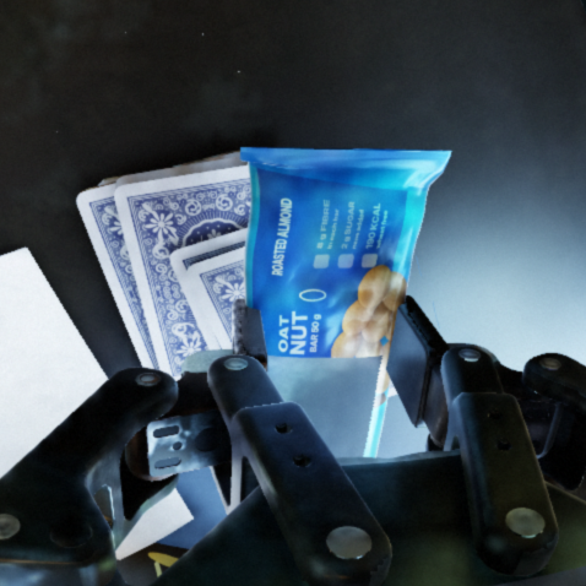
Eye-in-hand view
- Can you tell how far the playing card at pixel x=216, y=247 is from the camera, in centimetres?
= 21.0
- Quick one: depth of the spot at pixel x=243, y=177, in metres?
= 0.200
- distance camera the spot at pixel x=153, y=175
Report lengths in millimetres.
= 198
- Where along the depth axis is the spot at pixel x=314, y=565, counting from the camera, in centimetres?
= 7.3
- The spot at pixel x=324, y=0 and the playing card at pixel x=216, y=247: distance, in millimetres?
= 91
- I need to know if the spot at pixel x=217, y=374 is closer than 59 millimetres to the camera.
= No.
